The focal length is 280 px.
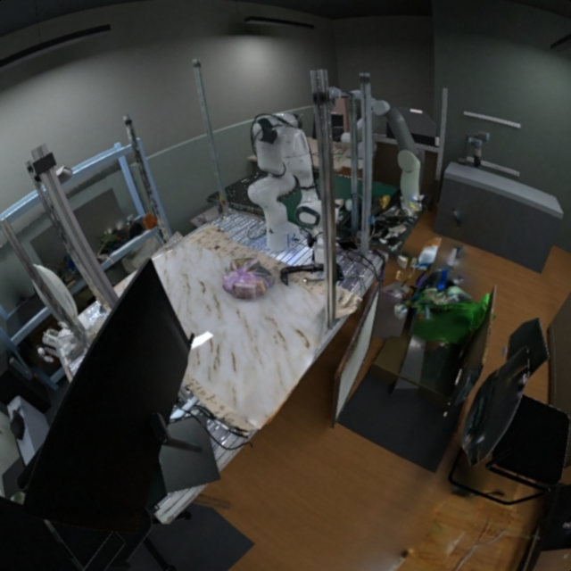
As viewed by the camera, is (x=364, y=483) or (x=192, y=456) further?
(x=364, y=483)

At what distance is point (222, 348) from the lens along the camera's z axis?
40.90 inches

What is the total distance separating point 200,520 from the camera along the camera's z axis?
3.472 ft

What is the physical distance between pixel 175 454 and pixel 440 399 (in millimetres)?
1415

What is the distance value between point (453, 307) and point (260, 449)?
136.9 cm

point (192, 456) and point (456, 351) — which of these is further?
point (456, 351)

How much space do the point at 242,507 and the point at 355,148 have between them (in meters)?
1.935

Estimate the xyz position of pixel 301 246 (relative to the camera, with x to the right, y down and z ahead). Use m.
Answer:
(0.085, -0.210, 1.496)

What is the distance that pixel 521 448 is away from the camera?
0.741 meters

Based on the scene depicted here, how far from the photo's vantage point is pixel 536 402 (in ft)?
2.832

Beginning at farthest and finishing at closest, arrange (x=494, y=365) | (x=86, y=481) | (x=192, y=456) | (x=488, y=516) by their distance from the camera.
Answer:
1. (x=494, y=365)
2. (x=488, y=516)
3. (x=192, y=456)
4. (x=86, y=481)

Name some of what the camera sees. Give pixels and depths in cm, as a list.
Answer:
- computer monitor (74, 460): 30.2 cm
- beige calligraphy cloth (212, 236): 167.4 cm

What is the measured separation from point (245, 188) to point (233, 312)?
154.8 cm

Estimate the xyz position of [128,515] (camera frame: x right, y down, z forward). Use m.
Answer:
(-0.355, 0.518, 0.401)

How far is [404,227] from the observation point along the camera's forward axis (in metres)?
1.612

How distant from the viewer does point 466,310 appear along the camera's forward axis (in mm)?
1365

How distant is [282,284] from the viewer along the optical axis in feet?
4.191

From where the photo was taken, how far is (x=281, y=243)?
1.438 m
